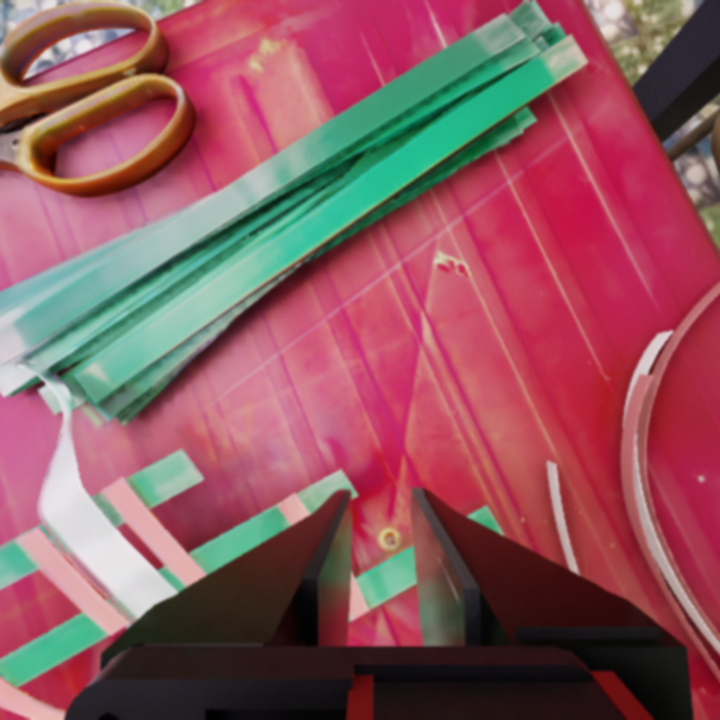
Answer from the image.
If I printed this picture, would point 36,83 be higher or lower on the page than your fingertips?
higher
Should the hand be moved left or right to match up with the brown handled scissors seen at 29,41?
left
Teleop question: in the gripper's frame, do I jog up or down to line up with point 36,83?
up
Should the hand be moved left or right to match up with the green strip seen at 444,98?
right
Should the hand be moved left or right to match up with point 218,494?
left
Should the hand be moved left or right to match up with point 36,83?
left
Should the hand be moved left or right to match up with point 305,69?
left
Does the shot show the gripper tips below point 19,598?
no
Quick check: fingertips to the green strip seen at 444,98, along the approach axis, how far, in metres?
0.030m
